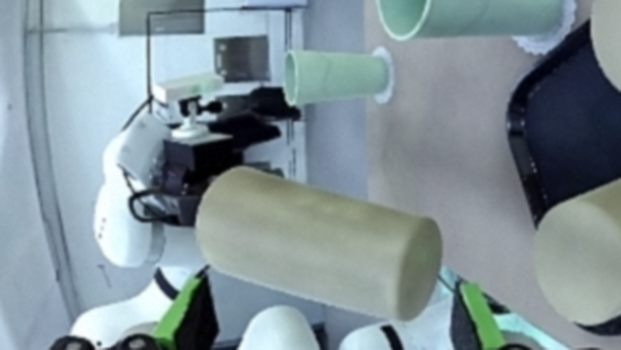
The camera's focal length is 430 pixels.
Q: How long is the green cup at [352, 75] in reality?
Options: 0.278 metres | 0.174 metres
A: 0.174 metres
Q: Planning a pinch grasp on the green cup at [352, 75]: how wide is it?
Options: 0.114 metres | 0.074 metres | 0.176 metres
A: 0.074 metres
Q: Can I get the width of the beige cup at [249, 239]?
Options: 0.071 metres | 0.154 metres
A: 0.071 metres
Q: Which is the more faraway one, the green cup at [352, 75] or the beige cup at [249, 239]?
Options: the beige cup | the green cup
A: the green cup
